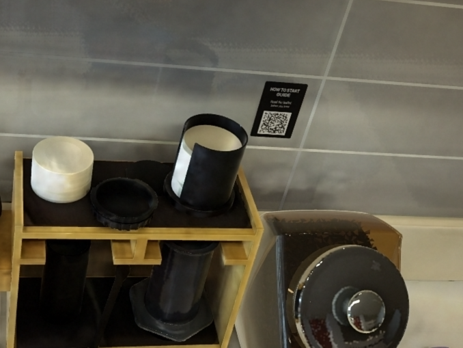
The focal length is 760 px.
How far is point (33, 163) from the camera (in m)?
0.768
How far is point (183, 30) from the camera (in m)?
0.797
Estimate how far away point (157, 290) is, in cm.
85.6
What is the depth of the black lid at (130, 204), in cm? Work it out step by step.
True span ≈ 6.8 cm
Edges: (90, 204), (157, 204)
Apparent span = 157 - 90 = 67 px
Depth = focal length * true span / apparent span = 760 * 6.8 / 67 = 77.1 cm
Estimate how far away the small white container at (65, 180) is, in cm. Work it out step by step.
True span ≈ 7.1 cm
Edges: (60, 202), (63, 136)
Apparent span = sqrt((63 - 60)^2 + (202 - 136)^2) = 66 px
Depth = focal length * true span / apparent span = 760 * 7.1 / 66 = 81.8 cm
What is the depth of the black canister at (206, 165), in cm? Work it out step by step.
True span ≈ 11.0 cm
Edges: (190, 215), (223, 116)
Apparent span = sqrt((223 - 190)^2 + (215 - 116)^2) = 104 px
Depth = focal length * true span / apparent span = 760 * 11.0 / 104 = 80.4 cm
